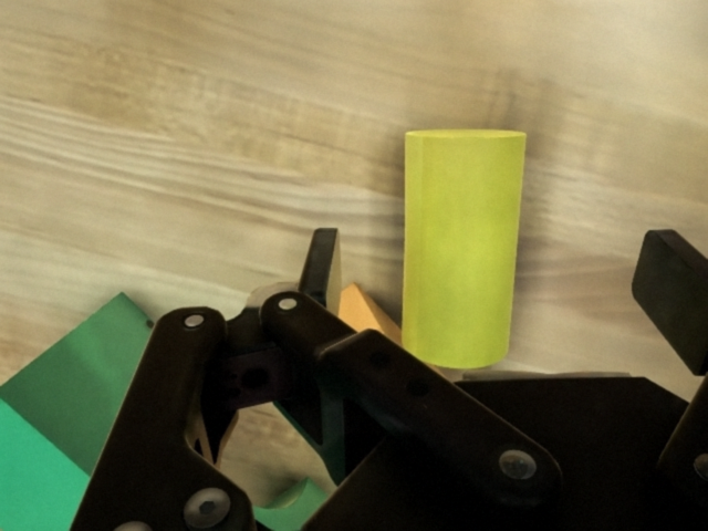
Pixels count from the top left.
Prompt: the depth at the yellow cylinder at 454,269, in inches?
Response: About 6.5 in.

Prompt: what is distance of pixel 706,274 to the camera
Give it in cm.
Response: About 12.3 cm.

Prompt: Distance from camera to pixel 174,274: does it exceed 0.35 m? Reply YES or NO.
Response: NO.

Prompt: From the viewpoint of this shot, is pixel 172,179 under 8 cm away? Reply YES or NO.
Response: NO.

